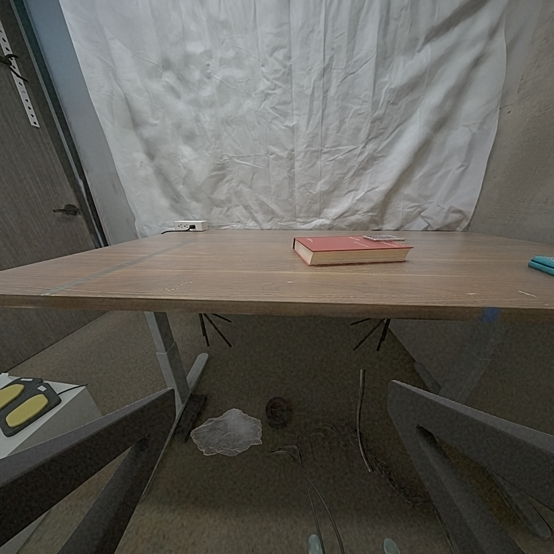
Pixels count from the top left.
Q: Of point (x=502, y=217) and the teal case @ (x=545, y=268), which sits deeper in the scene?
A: point (x=502, y=217)
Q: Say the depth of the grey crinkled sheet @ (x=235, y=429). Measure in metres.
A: 0.786 metres
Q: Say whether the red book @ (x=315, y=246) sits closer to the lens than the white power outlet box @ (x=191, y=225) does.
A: yep
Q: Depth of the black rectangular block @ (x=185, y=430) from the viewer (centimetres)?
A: 80.8 centimetres
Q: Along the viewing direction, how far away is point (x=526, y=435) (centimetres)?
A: 3.5 centimetres
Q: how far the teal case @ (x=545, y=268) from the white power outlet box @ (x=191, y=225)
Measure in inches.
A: 42.9 inches
